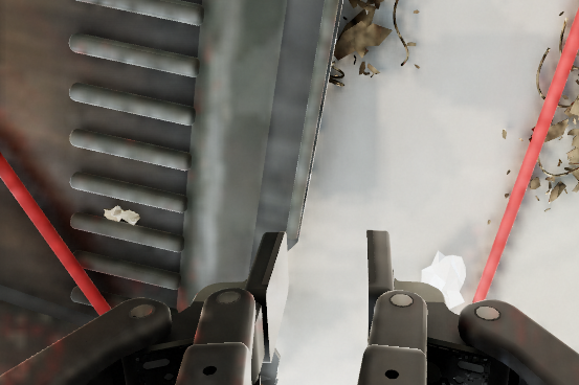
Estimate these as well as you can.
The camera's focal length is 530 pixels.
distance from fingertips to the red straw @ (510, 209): 0.098 metres
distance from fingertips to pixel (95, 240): 0.113 metres
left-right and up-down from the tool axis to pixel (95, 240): left: 0.101 metres, then down: 0.018 metres
